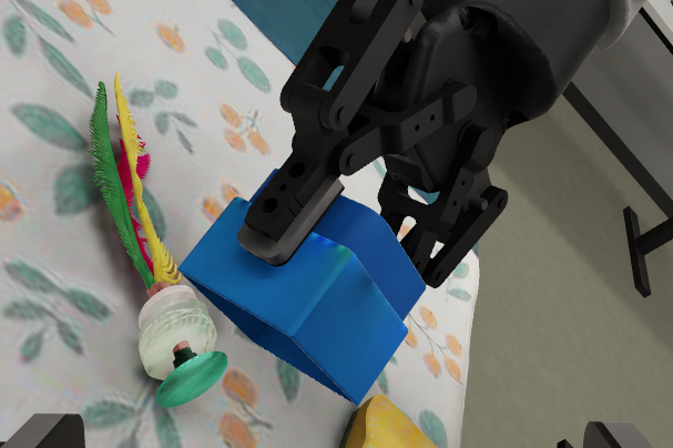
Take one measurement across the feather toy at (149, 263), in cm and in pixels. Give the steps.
Actual size ≈ 16.9 cm
Opposite edges: (92, 110), (198, 396)
Size in the image = sqrt((198 - 92)^2 + (396 - 110)^2) = 305 px
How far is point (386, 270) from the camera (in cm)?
30.7
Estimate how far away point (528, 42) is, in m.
0.318
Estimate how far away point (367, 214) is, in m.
0.294
